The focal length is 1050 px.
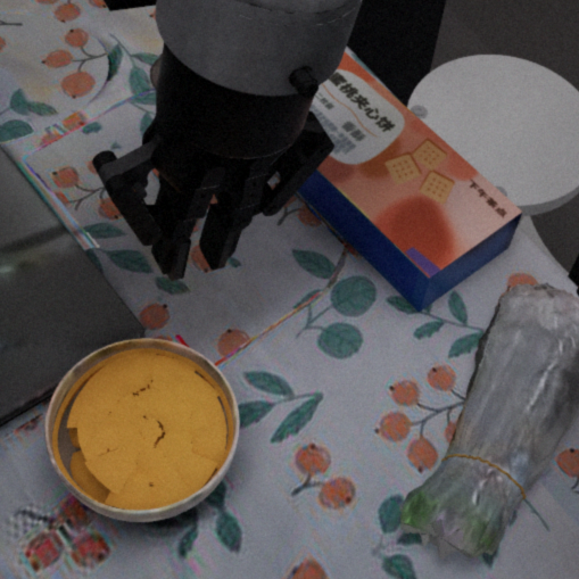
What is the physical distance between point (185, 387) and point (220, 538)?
3.90 inches

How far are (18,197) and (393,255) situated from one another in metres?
0.28

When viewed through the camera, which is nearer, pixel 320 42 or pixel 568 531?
pixel 320 42

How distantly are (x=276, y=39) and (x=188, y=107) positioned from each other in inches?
2.63

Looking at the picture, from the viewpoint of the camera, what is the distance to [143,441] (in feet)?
2.15

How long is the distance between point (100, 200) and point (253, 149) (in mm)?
329

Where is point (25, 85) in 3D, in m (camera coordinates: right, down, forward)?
(-0.213, -0.164, 0.860)

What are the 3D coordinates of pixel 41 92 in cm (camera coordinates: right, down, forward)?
(-20.0, -15.8, 85.7)

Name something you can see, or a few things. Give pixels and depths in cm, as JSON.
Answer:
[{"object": "bowl", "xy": [65, 394], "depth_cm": 66.5}]

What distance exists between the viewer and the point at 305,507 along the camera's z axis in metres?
0.68

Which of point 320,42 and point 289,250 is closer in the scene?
point 320,42

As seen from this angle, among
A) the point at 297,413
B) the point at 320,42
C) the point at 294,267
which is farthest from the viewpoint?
the point at 294,267

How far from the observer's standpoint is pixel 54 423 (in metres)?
0.65

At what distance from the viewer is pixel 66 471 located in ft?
2.08

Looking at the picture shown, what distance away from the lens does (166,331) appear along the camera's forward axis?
0.74m

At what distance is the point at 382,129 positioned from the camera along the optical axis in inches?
31.24

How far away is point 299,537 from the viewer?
66.9 centimetres

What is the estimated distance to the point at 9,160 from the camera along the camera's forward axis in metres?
0.80
